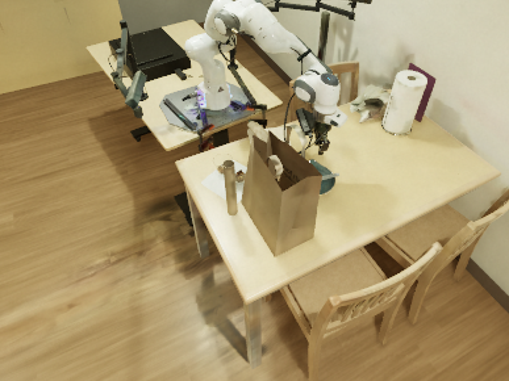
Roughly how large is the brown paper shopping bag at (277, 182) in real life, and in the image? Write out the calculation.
Real span ≈ 43.3 cm
Opposite edges: (260, 139), (303, 243)
Span in pixels = √((303 − 260)² + (243 − 139)²) = 113 px
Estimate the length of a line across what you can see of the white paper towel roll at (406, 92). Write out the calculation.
Real span ≈ 31.3 cm
Opposite edges: (393, 132), (414, 70)
Span in pixels = √((414 − 393)² + (132 − 70)²) = 65 px
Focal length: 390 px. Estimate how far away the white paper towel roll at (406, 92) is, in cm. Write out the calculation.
Distance from the camera = focal length × real span ÷ span in pixels = 390 × 31.3 ÷ 65 = 187.8 cm
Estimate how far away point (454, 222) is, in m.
1.968
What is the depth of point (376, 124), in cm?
201.3
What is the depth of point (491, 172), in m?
1.767
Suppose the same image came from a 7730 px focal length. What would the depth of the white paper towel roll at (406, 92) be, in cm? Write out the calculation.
Distance from the camera = focal length × real span ÷ span in pixels = 7730 × 31.3 ÷ 65 = 3722.3 cm
